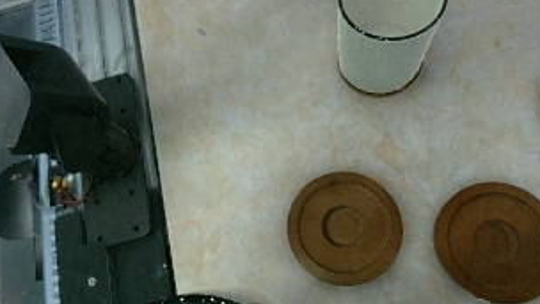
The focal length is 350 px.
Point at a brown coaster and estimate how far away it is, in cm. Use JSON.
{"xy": [345, 228], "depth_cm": 34.6}
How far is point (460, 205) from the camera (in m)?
0.34
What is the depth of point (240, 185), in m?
0.38
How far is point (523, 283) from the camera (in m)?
0.32
